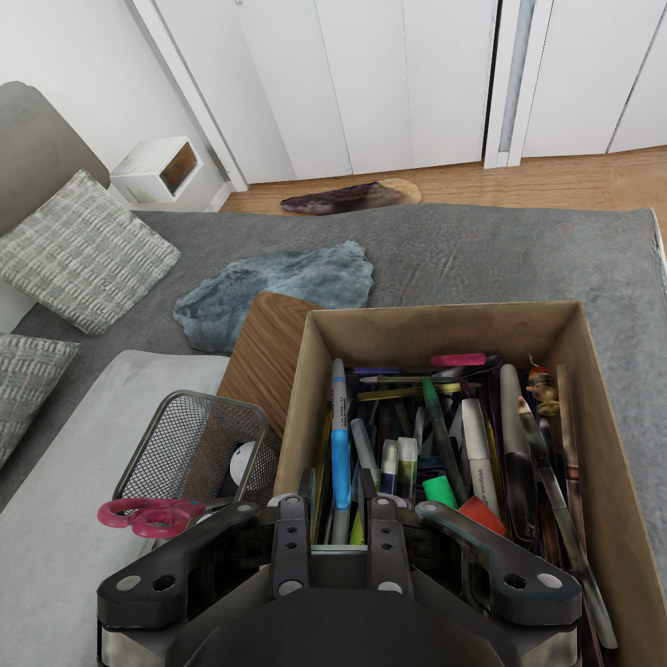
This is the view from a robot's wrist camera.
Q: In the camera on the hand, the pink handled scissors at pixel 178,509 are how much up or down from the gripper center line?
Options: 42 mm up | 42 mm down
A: 42 mm down
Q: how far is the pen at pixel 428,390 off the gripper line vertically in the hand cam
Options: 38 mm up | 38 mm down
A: 38 mm up
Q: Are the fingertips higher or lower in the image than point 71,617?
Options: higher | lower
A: higher
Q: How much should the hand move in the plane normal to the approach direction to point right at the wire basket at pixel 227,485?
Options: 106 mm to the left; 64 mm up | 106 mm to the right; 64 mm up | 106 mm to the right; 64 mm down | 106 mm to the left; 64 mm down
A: 106 mm to the left; 64 mm down
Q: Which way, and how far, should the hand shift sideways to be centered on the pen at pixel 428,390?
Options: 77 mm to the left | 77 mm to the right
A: 77 mm to the right
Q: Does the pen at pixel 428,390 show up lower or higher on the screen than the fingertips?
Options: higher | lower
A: higher
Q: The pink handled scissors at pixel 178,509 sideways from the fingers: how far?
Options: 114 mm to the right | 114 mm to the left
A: 114 mm to the left
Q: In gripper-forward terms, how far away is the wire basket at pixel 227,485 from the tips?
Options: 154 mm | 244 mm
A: 154 mm
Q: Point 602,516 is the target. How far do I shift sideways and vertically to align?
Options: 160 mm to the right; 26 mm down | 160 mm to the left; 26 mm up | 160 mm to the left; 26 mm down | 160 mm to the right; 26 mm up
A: 160 mm to the right; 26 mm down
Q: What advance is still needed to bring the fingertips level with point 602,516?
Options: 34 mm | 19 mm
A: 19 mm
